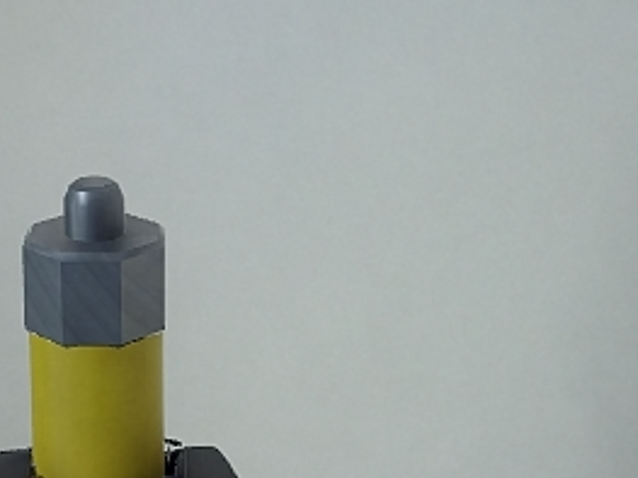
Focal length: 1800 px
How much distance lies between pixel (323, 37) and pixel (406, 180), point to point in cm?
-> 1.9cm
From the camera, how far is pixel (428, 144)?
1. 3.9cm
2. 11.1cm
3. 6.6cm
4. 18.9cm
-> 4
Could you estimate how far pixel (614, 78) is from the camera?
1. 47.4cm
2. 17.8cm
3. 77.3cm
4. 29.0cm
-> 2
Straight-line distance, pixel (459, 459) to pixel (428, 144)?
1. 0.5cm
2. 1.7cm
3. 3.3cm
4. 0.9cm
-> 3
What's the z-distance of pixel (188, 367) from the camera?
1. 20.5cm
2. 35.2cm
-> 1
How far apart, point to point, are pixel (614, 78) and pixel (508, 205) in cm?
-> 1.7cm
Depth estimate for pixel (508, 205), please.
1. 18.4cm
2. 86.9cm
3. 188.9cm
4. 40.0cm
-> 1
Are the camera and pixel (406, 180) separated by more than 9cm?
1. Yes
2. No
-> 1
